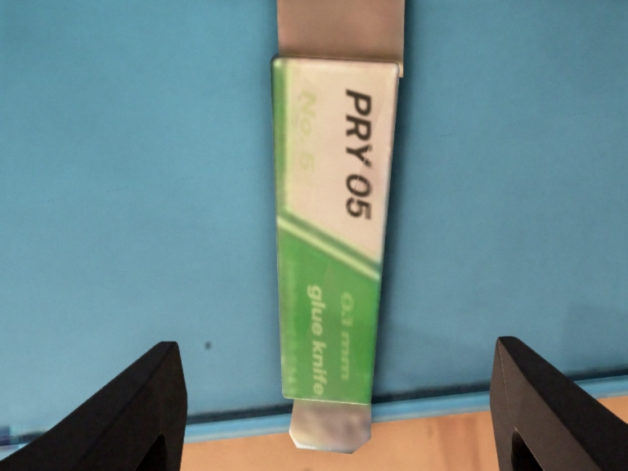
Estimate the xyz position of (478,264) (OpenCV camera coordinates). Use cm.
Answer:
(3.5, 0.6, 15.0)

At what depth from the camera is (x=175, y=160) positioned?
0.140 m

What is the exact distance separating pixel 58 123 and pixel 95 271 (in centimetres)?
3.5

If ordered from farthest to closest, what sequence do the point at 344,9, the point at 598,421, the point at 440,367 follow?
1. the point at 440,367
2. the point at 344,9
3. the point at 598,421

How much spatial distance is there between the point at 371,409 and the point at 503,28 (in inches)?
3.68

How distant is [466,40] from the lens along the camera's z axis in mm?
125

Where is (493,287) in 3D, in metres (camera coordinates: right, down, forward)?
(0.039, 0.011, 0.153)

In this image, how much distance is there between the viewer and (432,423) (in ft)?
0.584

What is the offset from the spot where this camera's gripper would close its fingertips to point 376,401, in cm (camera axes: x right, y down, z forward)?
(1.1, 1.8, 5.5)

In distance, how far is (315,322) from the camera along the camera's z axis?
0.153 metres

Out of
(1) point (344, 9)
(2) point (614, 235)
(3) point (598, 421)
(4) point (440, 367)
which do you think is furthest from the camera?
(4) point (440, 367)

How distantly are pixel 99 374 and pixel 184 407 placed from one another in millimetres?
62

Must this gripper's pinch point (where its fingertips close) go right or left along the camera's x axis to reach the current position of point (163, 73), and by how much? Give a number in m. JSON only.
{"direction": "left", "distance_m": 0.032}

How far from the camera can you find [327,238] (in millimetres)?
141

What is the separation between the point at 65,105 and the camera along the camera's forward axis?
0.134m

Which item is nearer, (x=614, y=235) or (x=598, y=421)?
(x=598, y=421)

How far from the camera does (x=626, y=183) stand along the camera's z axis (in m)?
0.139

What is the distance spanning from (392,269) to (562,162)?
0.134 feet

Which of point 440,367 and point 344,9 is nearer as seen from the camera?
point 344,9

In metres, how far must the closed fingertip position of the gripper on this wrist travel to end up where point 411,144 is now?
0.047

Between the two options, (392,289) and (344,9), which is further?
(392,289)

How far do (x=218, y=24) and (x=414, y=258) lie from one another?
0.062 metres

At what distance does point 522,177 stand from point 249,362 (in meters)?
0.075

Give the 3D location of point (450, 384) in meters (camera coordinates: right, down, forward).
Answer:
(0.033, 0.036, 0.169)

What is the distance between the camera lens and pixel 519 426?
97 millimetres

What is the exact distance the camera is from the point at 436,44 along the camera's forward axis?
0.413 feet

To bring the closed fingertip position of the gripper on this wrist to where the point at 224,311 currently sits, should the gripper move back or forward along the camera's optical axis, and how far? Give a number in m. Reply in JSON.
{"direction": "forward", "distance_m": 0.043}
